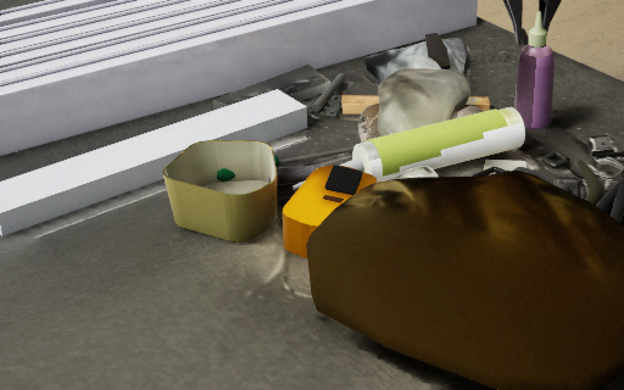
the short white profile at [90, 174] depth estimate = 1.60 metres.
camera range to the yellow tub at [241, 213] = 1.49 metres.
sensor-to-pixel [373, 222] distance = 1.39 metres.
